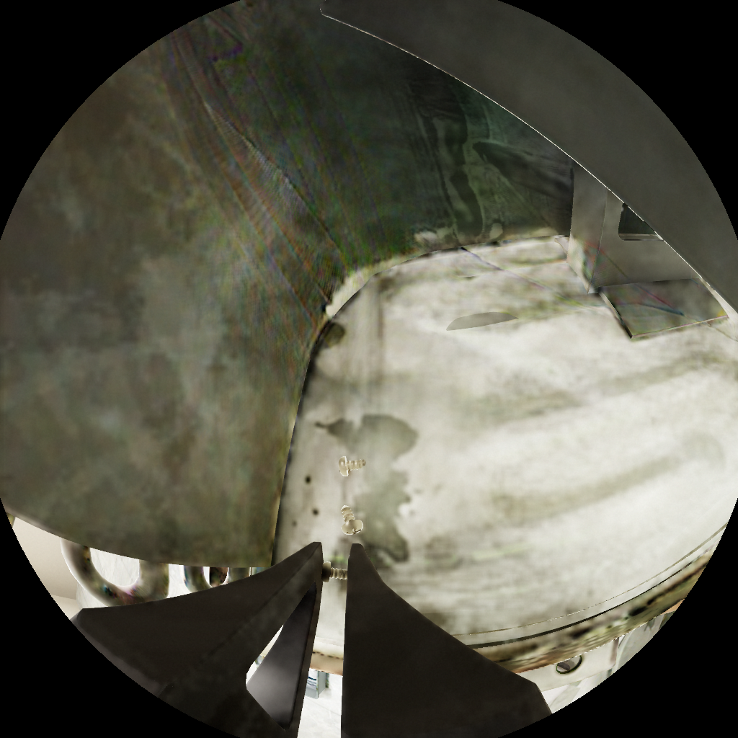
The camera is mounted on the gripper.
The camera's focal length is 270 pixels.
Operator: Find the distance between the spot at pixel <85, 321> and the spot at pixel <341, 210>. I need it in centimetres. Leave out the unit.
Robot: 13.5
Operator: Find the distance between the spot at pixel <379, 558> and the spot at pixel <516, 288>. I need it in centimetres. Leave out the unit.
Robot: 14.3
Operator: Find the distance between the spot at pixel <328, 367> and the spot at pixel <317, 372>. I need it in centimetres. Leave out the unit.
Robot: 0.7
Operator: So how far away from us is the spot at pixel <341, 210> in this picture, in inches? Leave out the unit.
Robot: 5.2
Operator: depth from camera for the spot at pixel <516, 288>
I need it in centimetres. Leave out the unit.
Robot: 12.8
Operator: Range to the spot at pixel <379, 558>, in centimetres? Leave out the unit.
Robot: 7.5
